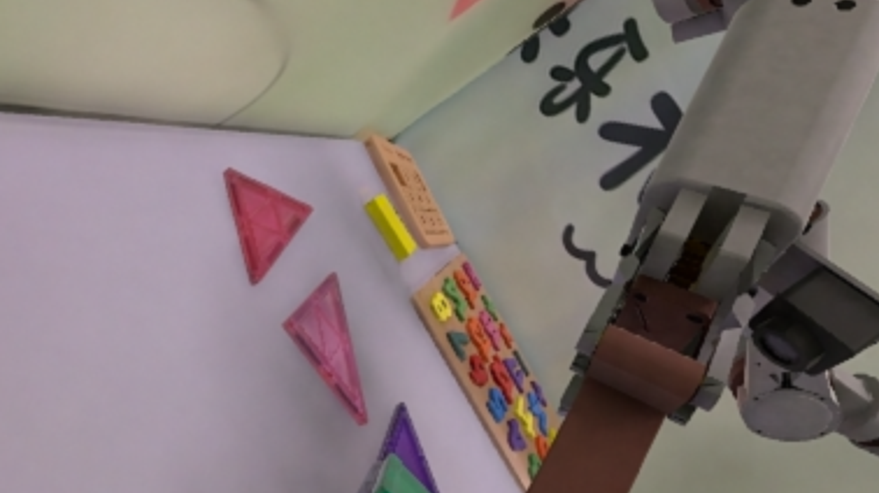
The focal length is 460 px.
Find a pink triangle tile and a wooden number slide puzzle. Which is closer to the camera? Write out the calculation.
Pink triangle tile: pixel (326, 345), depth ≈ 25.2 cm
Wooden number slide puzzle: pixel (384, 161), depth ≈ 47.7 cm
Compare the depths: 25.2 < 47.7
Closer to the camera: pink triangle tile
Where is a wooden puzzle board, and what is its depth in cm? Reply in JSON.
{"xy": [515, 463], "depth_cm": 40.8}
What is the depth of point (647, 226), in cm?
13.1
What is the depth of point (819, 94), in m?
0.129
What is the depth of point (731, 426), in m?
0.583
